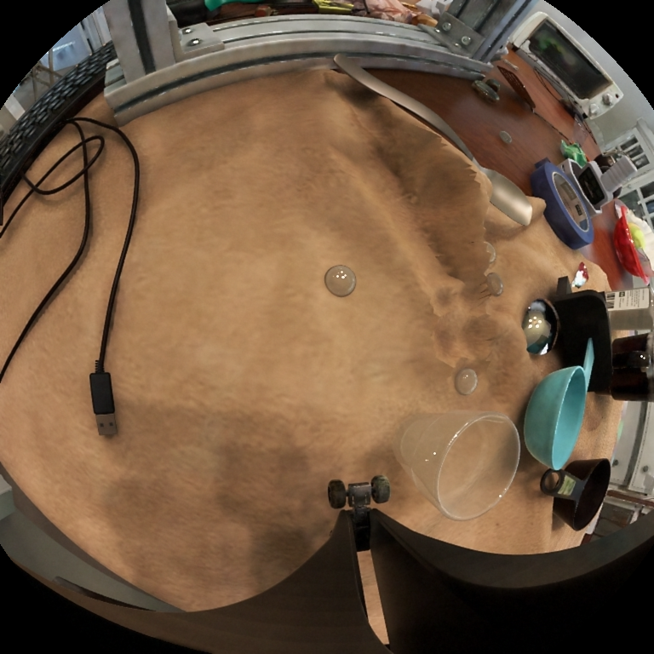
To aim at the light blue measuring cup at pixel (x=542, y=420), where should the TCP go, across and up or down? Measure in mm.
Translate 114 mm to the right and 15 mm up.
the clear cup at pixel (x=473, y=444) relative to the jaws, all three axes please
Measure in mm.
Go 68 mm to the right, 4 mm up and 34 mm forward.
How deep is the light blue measuring cup at pixel (x=542, y=420) relative to the fingertips, in the gripper's pointing direction? Measure in mm.
30 mm in the pointing direction.
Report the horizontal and vertical correction that brings the gripper in line with the usb cable. Measure in mm.
Move 136 mm to the left and 28 mm up to align with the usb cable.
Which lies nearer to the arm's fingertips, the glass pebble at pixel (x=339, y=278) or the silver spoon at pixel (x=507, y=200)?
Should be the glass pebble.
How far should I advance the hand so its fingertips are level with the usb cable? Measure in mm.
Around 29 mm forward.
